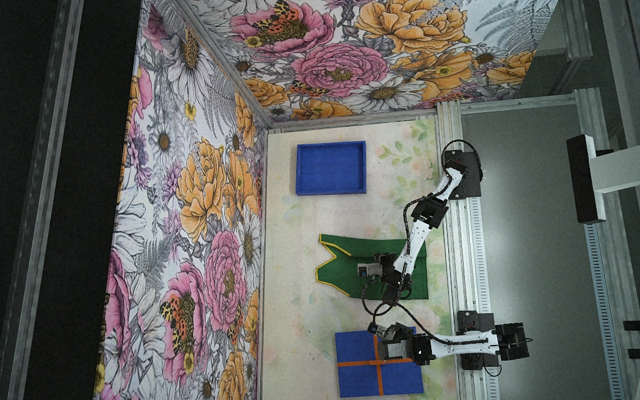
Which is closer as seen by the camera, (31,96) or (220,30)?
(220,30)

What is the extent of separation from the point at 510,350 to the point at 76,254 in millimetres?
2143

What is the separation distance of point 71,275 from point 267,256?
1.183 m

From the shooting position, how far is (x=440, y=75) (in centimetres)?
168.9

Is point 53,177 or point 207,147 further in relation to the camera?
point 207,147

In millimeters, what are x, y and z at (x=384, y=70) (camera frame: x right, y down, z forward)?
(230, -466, 1655)

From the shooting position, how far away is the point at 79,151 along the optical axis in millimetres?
2472

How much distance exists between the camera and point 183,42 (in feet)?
4.326

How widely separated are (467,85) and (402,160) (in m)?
0.374

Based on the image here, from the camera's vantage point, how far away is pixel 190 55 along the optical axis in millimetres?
1361

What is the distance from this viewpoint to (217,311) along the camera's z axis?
1.452 meters

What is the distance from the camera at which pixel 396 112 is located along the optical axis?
6.414ft

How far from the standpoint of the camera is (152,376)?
3.549 ft

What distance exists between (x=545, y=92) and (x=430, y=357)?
1931 mm

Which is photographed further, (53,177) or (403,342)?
(403,342)

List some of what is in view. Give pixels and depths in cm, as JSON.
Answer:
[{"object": "box", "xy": [316, 172], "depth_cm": 191.5}]

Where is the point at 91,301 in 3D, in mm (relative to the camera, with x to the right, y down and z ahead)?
(-1239, 551, 2497)

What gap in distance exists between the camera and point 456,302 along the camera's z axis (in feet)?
5.528
